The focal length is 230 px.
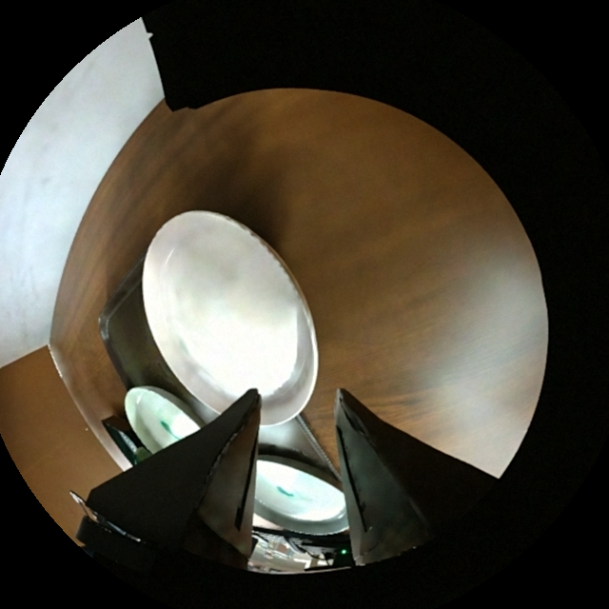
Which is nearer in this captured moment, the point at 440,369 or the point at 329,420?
the point at 440,369

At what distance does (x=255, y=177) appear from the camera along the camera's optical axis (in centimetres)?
15.8

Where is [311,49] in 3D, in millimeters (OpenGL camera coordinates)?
(1, 20, -10)

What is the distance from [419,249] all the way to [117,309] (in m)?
0.36

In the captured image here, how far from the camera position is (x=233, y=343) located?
0.18 meters

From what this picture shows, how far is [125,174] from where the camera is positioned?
193 millimetres

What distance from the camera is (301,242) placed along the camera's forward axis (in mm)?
163

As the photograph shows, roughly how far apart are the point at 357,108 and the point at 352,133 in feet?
0.08

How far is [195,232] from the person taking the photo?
0.521 ft

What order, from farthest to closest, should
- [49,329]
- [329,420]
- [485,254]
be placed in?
[49,329] > [329,420] > [485,254]

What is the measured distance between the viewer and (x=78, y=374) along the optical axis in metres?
0.42

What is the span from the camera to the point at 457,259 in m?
0.14

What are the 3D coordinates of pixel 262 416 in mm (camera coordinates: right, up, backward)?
(-38, -99, -184)

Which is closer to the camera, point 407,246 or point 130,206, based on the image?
point 407,246

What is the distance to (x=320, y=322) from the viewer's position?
17.5cm

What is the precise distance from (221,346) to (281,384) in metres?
0.06

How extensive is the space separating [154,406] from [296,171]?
0.35 metres
